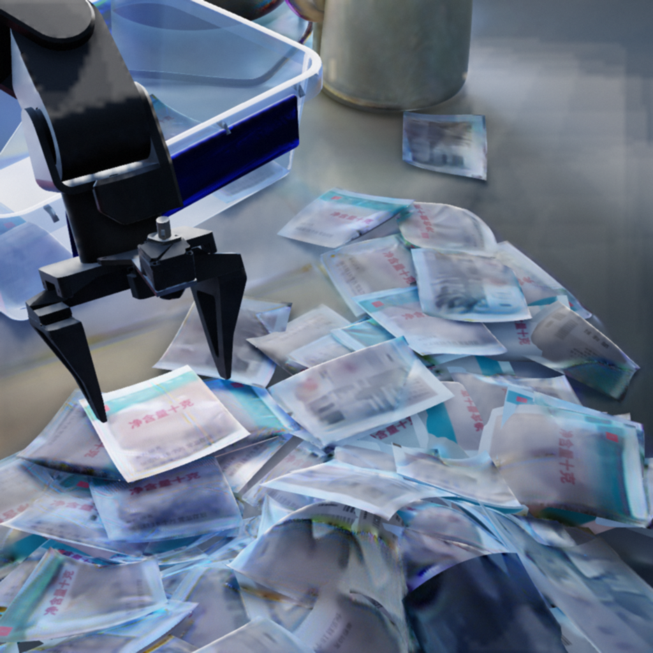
Query: Pick the nearer of the packet at pixel (451, 155) and the surface at (433, 282).
Result: The surface at (433, 282)
Query: Does the surface at (192, 436) appear closer to the camera than the surface at (450, 166) in this picture? (Y/N)
Result: Y
Query: How far back from the lens is the surface at (74, 271)?
Result: 28.8 inches
